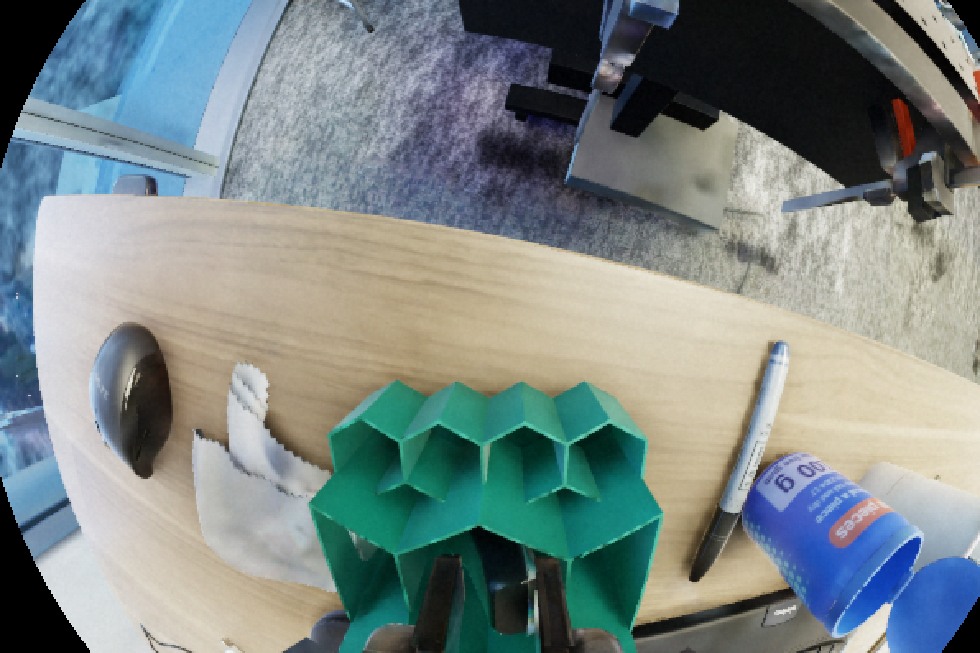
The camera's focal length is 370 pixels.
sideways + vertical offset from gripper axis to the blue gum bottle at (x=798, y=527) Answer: 12.6 cm right, 1.4 cm down
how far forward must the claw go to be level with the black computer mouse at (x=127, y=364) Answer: 3.3 cm
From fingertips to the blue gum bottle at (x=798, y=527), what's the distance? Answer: 12.7 cm
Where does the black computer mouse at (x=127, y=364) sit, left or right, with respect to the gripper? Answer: Left
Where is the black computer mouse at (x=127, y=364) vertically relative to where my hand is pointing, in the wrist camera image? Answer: 4.9 cm up
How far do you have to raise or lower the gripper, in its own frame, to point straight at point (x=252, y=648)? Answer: 23.3 cm down
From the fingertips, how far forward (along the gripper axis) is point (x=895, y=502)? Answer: 2.2 cm
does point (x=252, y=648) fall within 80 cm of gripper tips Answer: Yes
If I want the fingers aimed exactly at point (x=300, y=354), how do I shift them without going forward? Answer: 9.1 cm left, 5.4 cm up
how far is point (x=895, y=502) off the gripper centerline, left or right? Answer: 23.5 cm right
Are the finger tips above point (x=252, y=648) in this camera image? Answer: Yes
